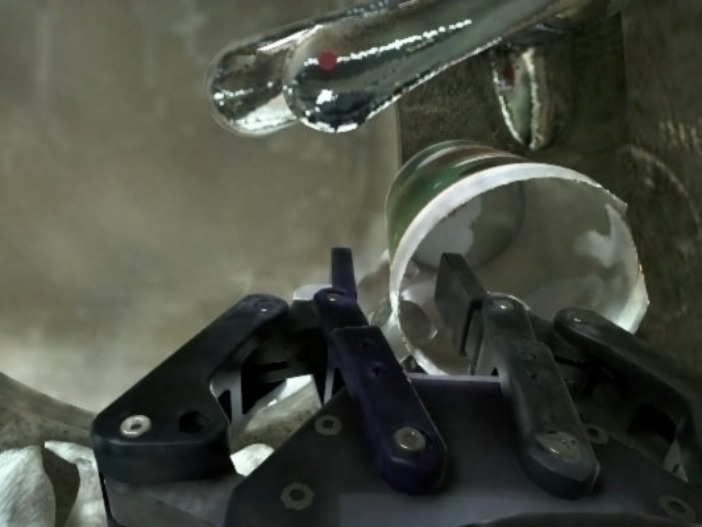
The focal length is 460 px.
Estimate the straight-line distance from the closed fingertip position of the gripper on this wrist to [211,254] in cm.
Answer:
26.8

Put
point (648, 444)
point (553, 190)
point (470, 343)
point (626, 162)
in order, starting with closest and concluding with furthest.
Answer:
point (648, 444)
point (470, 343)
point (553, 190)
point (626, 162)

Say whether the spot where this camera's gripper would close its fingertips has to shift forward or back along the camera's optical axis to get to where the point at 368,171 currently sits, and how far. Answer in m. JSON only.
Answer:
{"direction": "forward", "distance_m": 0.199}

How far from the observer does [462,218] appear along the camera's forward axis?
0.256m

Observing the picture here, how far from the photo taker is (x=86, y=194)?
0.372 meters

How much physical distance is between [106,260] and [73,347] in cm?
7.5

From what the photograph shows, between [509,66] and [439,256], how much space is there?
0.102 metres

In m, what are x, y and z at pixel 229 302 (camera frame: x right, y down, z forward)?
(-0.107, 0.034, 0.401)

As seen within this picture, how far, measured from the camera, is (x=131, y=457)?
0.075 m

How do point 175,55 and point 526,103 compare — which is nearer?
point 526,103

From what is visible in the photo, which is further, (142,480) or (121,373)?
(121,373)

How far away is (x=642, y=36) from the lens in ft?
0.696

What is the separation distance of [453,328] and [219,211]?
29.5cm

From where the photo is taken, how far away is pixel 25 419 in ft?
1.027

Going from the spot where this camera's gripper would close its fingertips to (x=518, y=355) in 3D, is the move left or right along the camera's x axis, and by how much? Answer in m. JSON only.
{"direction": "right", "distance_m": 0.019}

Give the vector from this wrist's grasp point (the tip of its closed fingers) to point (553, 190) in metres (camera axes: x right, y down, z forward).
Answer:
(0.074, -0.037, 0.034)

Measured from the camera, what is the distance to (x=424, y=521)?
7.0cm

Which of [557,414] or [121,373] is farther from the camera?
[121,373]

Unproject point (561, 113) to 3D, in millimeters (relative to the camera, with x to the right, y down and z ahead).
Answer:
(104, -74, 232)

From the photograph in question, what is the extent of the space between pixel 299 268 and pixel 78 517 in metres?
0.243

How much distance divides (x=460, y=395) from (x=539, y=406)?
16 mm

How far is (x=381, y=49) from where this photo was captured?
0.116m

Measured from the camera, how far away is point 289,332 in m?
0.120

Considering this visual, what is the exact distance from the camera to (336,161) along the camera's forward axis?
0.387 metres

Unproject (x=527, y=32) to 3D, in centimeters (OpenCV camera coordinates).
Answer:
(6.9, -9.0, 18.2)

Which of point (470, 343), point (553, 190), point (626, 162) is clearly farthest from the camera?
point (626, 162)

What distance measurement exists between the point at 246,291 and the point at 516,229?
0.238 m
